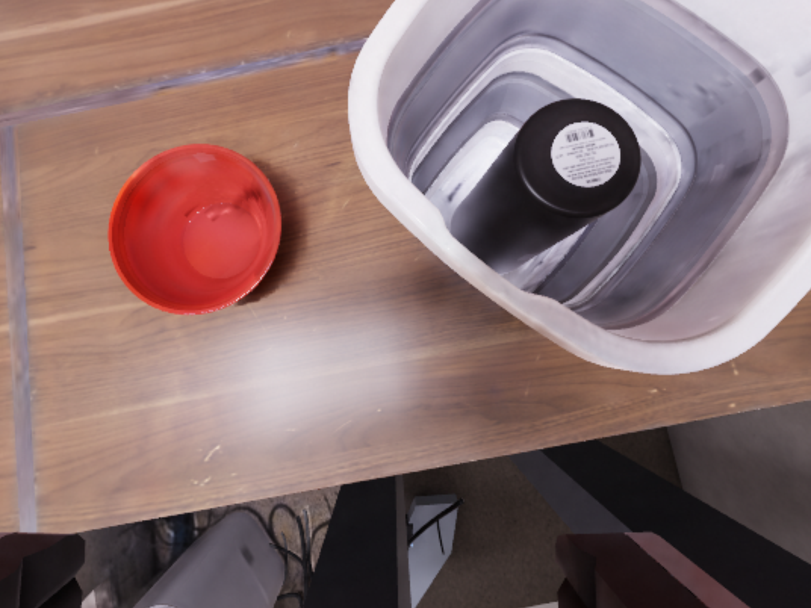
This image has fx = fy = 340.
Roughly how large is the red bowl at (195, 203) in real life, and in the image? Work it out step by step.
Real size ≈ 16.0 cm
Opposite edges: (108, 229), (281, 229)
Size in the image = 281 − 108 = 173 px
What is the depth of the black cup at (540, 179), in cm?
20.0
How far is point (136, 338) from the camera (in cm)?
35.9
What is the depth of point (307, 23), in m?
0.391
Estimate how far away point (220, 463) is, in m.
0.344
